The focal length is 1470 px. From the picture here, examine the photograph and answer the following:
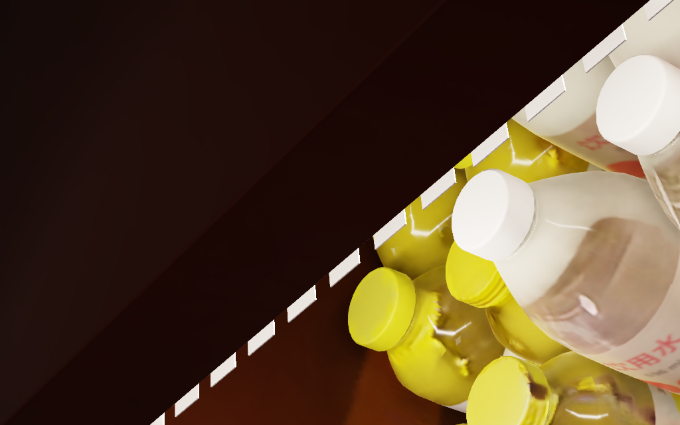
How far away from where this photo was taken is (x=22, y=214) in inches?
19.09

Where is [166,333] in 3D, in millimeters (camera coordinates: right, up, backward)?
(-48, -33, -407)

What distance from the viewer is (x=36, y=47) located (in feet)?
1.744

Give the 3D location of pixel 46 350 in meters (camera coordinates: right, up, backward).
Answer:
(-0.086, -0.040, -0.430)

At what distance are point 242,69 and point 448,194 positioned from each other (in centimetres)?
35.0

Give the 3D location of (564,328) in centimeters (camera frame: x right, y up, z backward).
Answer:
(8.1, -4.2, -52.8)

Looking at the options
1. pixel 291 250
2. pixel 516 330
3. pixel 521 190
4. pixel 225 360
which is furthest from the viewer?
pixel 516 330

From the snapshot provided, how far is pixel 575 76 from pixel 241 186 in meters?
0.249

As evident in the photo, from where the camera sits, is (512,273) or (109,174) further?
(512,273)

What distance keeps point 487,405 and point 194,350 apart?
208mm

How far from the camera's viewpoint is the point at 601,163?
0.621 metres

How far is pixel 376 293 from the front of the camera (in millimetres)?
685

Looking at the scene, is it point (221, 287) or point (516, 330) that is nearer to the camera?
point (221, 287)

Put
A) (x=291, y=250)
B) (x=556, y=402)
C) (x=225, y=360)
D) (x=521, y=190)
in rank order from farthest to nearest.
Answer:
1. (x=556, y=402)
2. (x=521, y=190)
3. (x=225, y=360)
4. (x=291, y=250)

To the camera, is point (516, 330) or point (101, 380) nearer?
point (101, 380)

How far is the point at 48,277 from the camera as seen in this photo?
1.470 ft

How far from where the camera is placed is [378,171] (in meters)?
0.358

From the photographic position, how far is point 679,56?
52.1 cm

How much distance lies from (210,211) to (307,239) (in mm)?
26

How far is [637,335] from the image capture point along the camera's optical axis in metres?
0.525

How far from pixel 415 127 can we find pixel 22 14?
10.22 inches

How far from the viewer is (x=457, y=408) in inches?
27.74

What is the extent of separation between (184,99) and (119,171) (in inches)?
1.40
